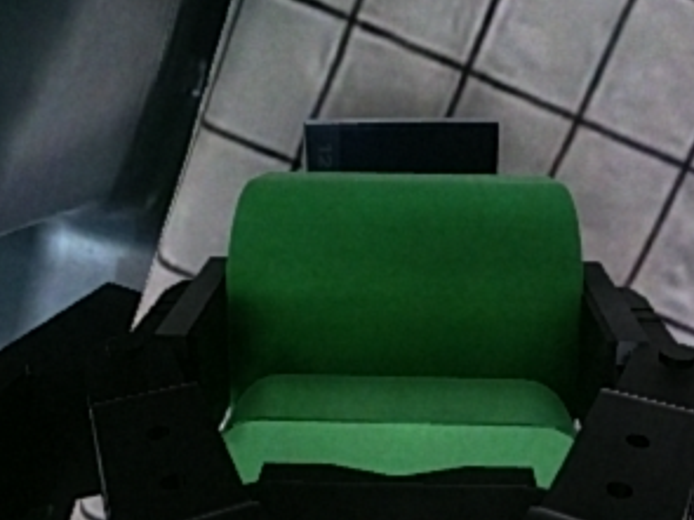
Input: How much distance separates the camera from the spot at column 149, row 342 in millimetres? Return JSON.
Output: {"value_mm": 113}
Input: How far away does the spot at column 436, row 316 sit from the point where this was shot in millimetres? Return JSON.
Output: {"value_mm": 131}
Input: closer to camera: the spot at column 551, row 445 or the spot at column 394, row 132? Return JSON.
Output: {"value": "spot at column 551, row 445"}
Input: in the picture how much farther away the spot at column 436, row 182 is than the spot at column 483, row 405
I need it in millimetres. Return JSON.
Output: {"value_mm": 25}
Input: How far into the scene is the spot at column 619, row 417, counting from the camera in millimetres? Return JSON.
Output: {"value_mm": 82}
